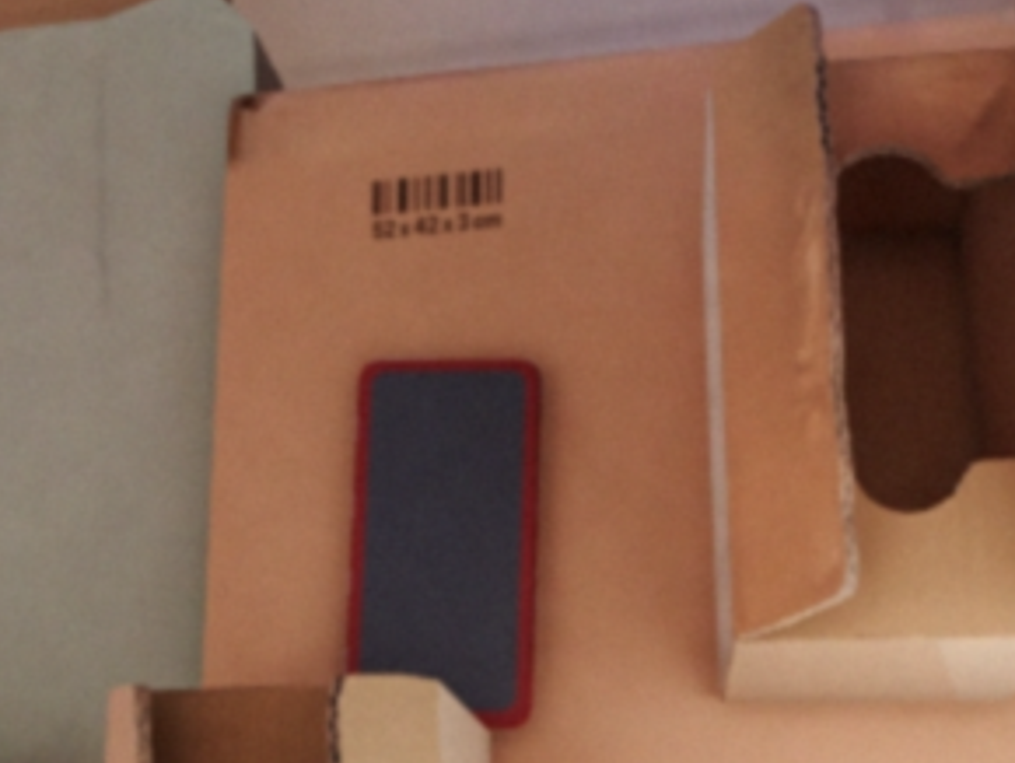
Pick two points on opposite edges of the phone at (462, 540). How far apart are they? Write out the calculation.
Physical size ~ 8.1 cm
Endpoints: (350, 537), (538, 543)
Size in pixels = sqrt((538 - 350)**2 + (543 - 537)**2) = 188 px
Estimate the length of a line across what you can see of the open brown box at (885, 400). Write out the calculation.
Physical size ~ 22.7 cm
Endpoints: (850, 59), (917, 699)
Size in pixels = sqrt((917 - 850)**2 + (699 - 59)**2) = 643 px
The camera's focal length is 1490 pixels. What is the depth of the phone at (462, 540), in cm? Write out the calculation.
Distance = focal length * physical size / size in pixels = 1490 * 8.1 / 188 = 64.2 cm
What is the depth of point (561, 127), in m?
0.680
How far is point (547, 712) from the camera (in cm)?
61.4
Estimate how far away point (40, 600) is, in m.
0.697
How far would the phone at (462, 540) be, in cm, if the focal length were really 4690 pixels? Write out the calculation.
Distance = focal length * physical size / size in pixels = 4690 * 8.1 / 188 = 202.1 cm
